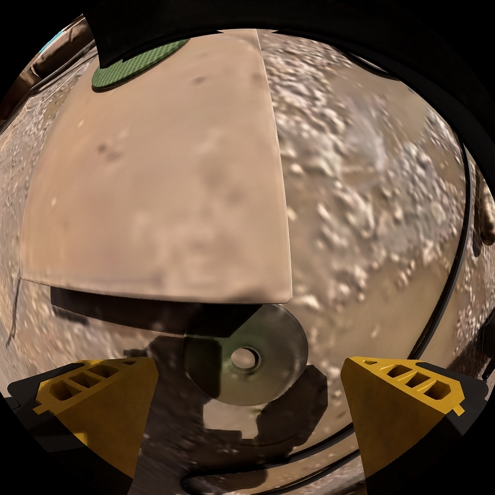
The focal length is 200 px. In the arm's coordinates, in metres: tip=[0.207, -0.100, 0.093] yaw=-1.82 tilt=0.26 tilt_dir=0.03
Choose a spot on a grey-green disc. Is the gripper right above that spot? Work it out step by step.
Grey-green disc: pixel (215, 334)
Spot straight below the gripper: (251, 352)
Error right in the picture ≈ -0.020 m
Error up in the picture ≈ 0.013 m
Picture right, in the arm's axes = (cos(yaw), sin(yaw)) = (cos(-1.82), sin(-1.82)) = (-0.247, -0.969)
Picture up, in the arm's axes = (-sin(yaw), cos(yaw)) = (0.969, -0.247)
Move = error right * picture right + error up * picture up = -0.020 * (-0.247, -0.969) + 0.013 * (0.969, -0.247) = (0.018, 0.016) m
Goal = tip + move = (0.207, -0.100) + (0.018, 0.016) = (0.225, -0.084) m
Distance to move = sqrt(0.018^2 + 0.016^2) = 0.024 m
Lined up (within 0.02 m)? 0.024 >= 0.02, so no
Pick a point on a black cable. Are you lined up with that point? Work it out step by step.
Black cable: pixel (443, 308)
Spot straight below the gripper: (251, 352)
Error right in the picture ≈ 0.149 m
Error up in the picture ≈ 0.014 m
Picture right, in the arm's axes = (cos(yaw), sin(yaw)) = (cos(-1.82), sin(-1.82)) = (-0.247, -0.969)
Picture up, in the arm's axes = (-sin(yaw), cos(yaw)) = (0.969, -0.247)
Move = error right * picture right + error up * picture up = 0.149 * (-0.247, -0.969) + 0.014 * (0.969, -0.247) = (-0.023, -0.148) m
Goal = tip + move = (0.207, -0.100) + (-0.023, -0.148) = (0.184, -0.248) m
Distance to move = sqrt((-0.023)^2 + (-0.148)^2) = 0.150 m
Lined up (within 0.02 m)? 0.150 >= 0.02, so no
